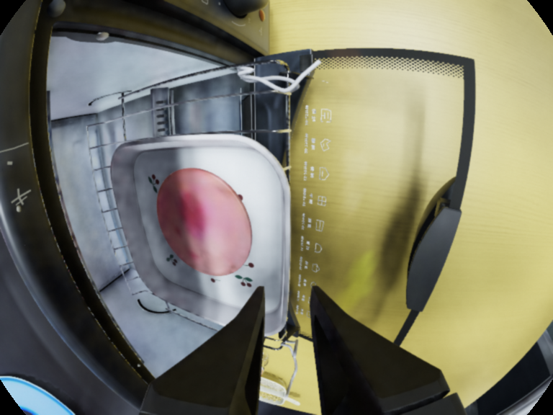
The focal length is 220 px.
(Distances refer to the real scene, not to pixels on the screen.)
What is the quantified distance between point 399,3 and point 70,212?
0.414 metres

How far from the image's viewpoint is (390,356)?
4.3 cm

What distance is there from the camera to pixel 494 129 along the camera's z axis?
0.120 metres

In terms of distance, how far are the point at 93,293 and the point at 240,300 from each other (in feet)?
0.417

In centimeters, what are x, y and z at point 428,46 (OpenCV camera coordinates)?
(12.4, -13.1, 11.9)

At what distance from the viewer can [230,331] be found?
0.061 m

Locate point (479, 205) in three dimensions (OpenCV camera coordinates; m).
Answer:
(0.188, -0.002, 0.147)

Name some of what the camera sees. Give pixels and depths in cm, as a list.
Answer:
- pink oval disc (199,229): 14.9 cm

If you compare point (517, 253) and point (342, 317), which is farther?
point (517, 253)

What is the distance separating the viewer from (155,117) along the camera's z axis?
0.554 ft

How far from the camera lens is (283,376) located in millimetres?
347

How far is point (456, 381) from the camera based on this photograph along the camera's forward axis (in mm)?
224

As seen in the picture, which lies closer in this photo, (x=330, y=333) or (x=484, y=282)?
(x=330, y=333)

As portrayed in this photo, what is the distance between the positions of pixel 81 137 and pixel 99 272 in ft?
0.620

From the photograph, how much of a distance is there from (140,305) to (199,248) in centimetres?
17.4

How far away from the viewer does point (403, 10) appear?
113 mm

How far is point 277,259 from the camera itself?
14.1 centimetres
